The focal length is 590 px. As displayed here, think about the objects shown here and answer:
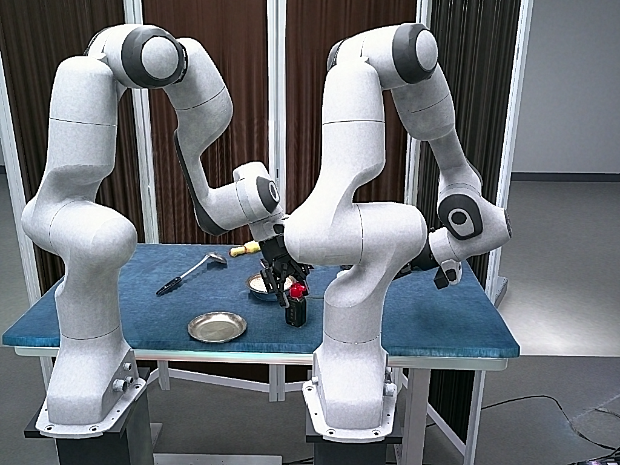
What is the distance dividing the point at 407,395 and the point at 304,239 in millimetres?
980

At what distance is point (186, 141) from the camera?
3.865 ft

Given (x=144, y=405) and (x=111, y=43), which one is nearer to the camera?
(x=111, y=43)

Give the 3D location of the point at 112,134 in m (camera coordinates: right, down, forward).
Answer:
(-0.341, -0.170, 1.025)

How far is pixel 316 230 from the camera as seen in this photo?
3.287 feet

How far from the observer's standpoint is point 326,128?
102.4 centimetres

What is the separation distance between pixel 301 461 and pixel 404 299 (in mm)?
790

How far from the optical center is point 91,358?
1.086m

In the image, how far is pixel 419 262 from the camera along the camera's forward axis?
1.376 m

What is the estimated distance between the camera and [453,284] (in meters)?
1.370

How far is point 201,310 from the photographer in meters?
1.499

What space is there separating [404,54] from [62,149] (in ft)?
1.957

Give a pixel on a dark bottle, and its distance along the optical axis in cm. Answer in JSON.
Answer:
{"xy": [298, 304], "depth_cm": 139.8}

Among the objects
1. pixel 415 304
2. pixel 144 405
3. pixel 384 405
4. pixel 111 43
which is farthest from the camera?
pixel 415 304

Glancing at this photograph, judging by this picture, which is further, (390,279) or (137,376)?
(137,376)

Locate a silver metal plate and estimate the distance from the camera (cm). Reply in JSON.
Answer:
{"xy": [231, 324], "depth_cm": 143.6}

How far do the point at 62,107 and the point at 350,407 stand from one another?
707mm

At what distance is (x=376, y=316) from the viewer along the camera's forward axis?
107.9cm

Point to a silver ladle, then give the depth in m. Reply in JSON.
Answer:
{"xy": [221, 260], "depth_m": 1.781}

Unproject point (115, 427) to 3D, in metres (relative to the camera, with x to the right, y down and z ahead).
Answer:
(-0.347, 0.349, 1.061)
